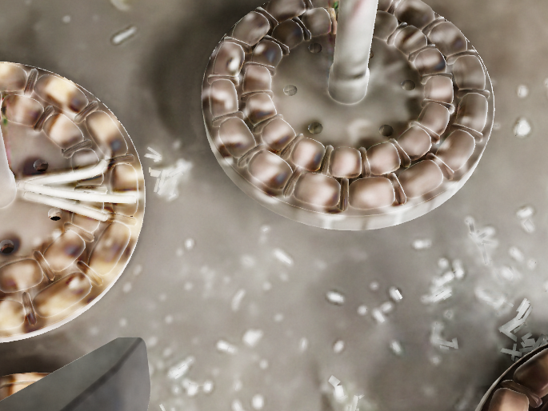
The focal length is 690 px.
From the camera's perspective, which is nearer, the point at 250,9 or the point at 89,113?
the point at 89,113

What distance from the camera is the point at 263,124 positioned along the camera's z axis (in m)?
0.32

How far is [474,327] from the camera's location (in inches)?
13.20

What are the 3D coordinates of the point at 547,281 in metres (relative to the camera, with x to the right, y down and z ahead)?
(0.134, 0.037, 0.338)

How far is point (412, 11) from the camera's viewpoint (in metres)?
0.34

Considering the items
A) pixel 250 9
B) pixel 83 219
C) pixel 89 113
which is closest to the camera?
pixel 83 219

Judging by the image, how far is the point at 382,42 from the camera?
34.4 cm

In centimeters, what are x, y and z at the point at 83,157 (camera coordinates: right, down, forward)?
(-9.2, -2.3, 33.5)

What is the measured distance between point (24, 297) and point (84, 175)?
0.06m

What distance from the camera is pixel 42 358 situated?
0.35 m

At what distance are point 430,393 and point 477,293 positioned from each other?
5.4cm

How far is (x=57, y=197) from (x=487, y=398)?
216 millimetres

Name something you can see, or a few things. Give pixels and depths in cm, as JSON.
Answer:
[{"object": "stator", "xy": [306, 127], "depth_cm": 31.8}]

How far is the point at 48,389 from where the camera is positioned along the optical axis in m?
0.09

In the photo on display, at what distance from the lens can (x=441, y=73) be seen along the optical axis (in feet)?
1.08

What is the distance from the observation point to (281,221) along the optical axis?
356mm

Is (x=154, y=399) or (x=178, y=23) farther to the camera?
(x=178, y=23)
